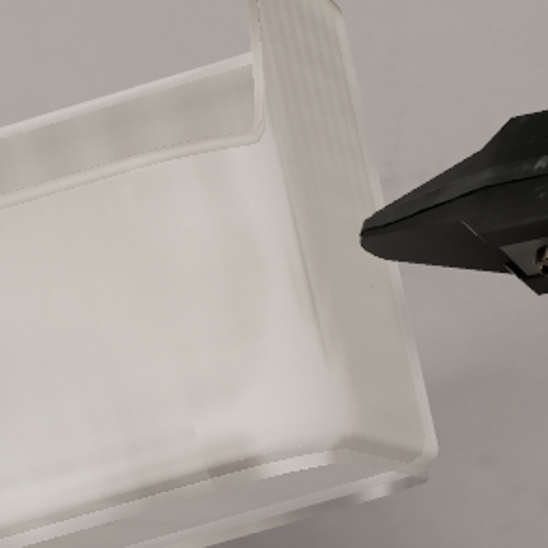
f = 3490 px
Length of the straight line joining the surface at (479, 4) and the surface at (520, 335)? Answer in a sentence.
I'd say 0.092 meters.
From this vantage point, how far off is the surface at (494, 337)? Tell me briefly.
Roughly 0.733 meters.
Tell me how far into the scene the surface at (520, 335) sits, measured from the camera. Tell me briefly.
0.732 meters.
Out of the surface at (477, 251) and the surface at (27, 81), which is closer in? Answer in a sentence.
The surface at (477, 251) is nearer the lens.
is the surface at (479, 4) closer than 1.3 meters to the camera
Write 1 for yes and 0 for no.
1
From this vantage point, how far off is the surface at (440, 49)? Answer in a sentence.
I'd estimate 0.782 meters.
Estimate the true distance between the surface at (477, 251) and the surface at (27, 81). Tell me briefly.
Roughly 0.228 meters.
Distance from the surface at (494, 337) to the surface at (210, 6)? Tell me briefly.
About 0.122 meters.
